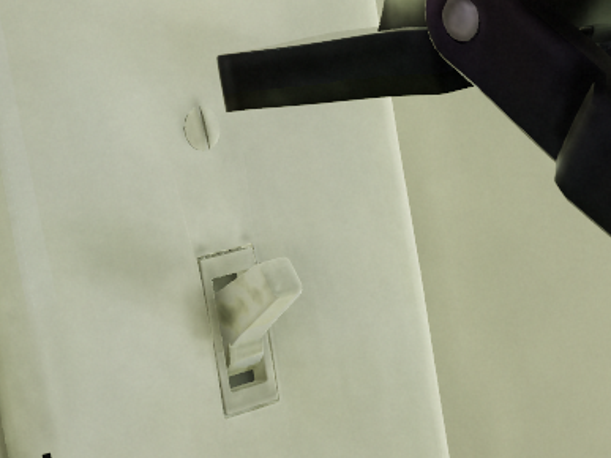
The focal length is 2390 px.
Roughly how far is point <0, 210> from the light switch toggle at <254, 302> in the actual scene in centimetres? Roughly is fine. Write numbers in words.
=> four centimetres
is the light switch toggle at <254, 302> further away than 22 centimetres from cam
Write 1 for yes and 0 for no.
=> 1
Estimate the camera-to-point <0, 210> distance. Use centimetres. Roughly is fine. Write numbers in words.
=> thirty-three centimetres
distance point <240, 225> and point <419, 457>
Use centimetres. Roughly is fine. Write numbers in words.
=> five centimetres
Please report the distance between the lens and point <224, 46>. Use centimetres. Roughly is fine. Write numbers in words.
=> thirty-six centimetres
